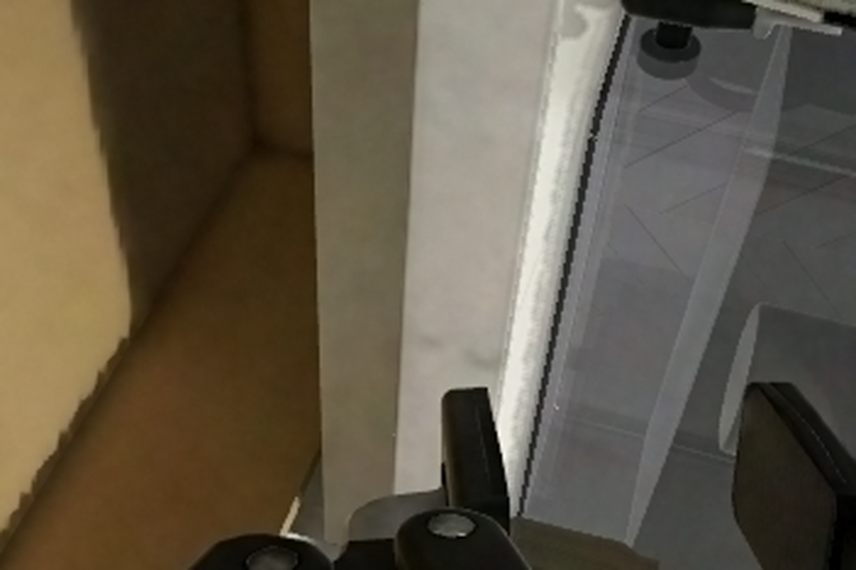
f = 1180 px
| TCP aim correction toward pixel (91,500) | 168 mm left, then 193 mm down |
| TCP aim correction toward pixel (325,483) | 58 mm left, then 181 mm down |
| TCP aim correction toward pixel (49,464) | 189 mm left, then 181 mm down |
